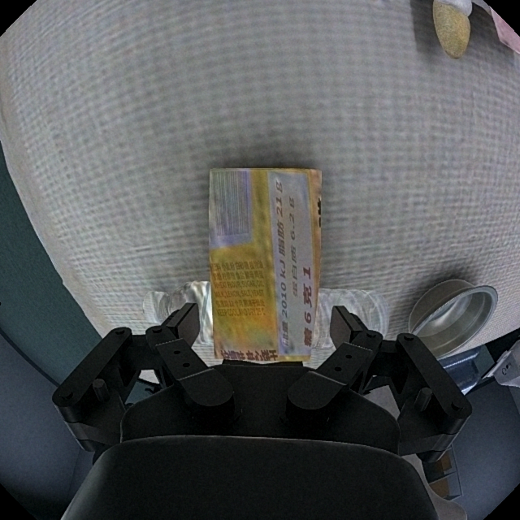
Work out how far left or right pixel column 275, row 158 is from the claw.
Right by 0.7 centimetres

How far is the steel bowl near column 453, row 309 from my fingertips?
About 26.9 centimetres

Find the left/right offset of pixel column 331, row 171 relative to the tips of the gripper.
Right by 4.8 centimetres

do i go right to grab pixel column 330, row 263? Write 1 for yes and 0 for no.
1

How far should I advance the hand so its fingertips are level with pixel column 330, row 263?
About 6.1 centimetres

How far does the TCP still need to travel forward to reach the level of pixel column 331, row 171?
About 2.7 centimetres

